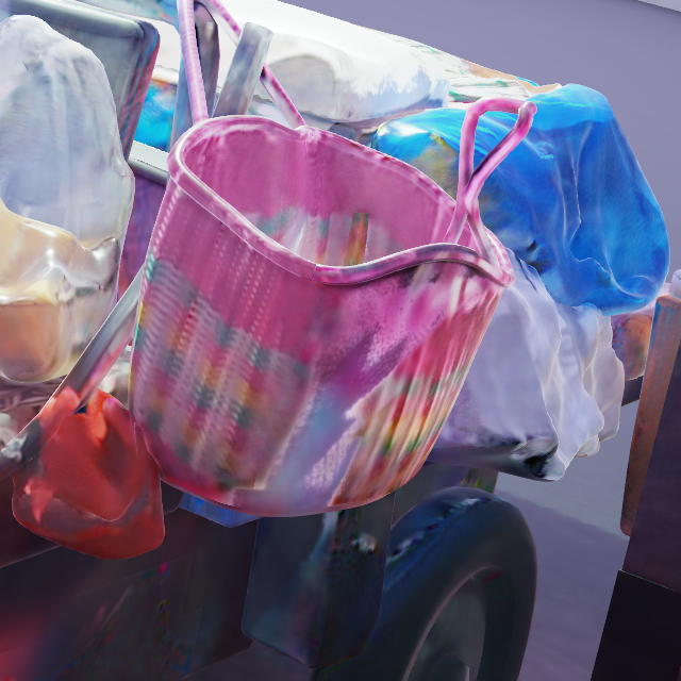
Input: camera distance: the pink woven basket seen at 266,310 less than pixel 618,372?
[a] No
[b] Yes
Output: [b] Yes
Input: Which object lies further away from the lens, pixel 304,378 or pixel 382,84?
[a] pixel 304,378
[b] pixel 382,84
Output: [b] pixel 382,84
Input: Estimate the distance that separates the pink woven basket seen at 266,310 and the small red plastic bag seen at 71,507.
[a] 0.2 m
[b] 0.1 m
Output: [a] 0.2 m
